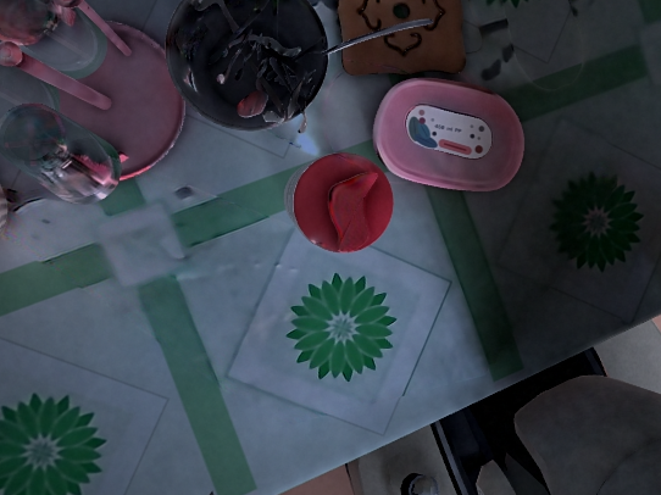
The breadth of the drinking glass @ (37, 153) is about 2.4in.
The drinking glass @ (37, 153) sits 20.8in from the camera.
